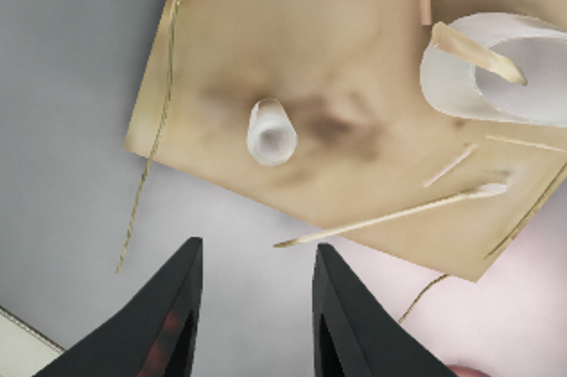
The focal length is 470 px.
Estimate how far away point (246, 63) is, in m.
0.171
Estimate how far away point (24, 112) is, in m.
0.190
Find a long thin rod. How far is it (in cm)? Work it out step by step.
Pixel: (479, 192)
Endpoints: (272, 244), (507, 185)
Size in the image = sqrt((507 - 272)^2 + (244 - 185)^2) = 242 px
Physical size: about 10.0 cm
Distance = focal length * physical size / size in the image = 470 * 10.0 / 242 = 19.4 cm
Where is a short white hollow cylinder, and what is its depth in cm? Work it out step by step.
Pixel: (264, 126)
Endpoints: (247, 143), (290, 122)
Size in the image = sqrt((290 - 247)^2 + (143 - 122)^2) = 48 px
Physical size: about 1.5 cm
Distance = focal length * physical size / size in the image = 470 * 1.5 / 48 = 14.7 cm
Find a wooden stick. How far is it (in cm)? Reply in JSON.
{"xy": [449, 40], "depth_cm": 8.6}
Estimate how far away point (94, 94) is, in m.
0.187
